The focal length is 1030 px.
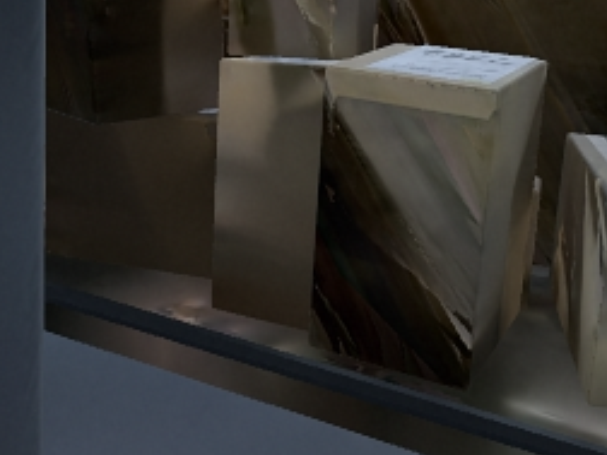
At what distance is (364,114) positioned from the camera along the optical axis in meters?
0.60

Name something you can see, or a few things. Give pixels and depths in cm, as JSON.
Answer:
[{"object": "parcel", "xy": [413, 208], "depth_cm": 59.7}]

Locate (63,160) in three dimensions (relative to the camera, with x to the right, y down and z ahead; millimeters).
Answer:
(-178, -50, 762)

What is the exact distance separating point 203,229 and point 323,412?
0.18 metres

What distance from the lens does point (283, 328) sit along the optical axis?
0.68m

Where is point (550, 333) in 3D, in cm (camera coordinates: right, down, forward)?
(16.6, 7.1, 70.1)

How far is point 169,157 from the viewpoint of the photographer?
739mm

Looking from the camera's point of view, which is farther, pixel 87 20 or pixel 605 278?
pixel 87 20

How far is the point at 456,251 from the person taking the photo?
0.59 meters

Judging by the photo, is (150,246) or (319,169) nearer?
(319,169)

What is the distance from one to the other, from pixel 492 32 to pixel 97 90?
0.31 metres

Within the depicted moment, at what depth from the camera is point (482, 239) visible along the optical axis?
0.58m

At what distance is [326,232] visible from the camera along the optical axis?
63.1 cm

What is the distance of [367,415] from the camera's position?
61.4 cm

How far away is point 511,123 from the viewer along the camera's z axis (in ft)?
1.97

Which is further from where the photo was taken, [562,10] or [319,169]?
[562,10]

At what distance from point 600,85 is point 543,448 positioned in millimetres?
328

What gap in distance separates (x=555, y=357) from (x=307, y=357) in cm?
16.0
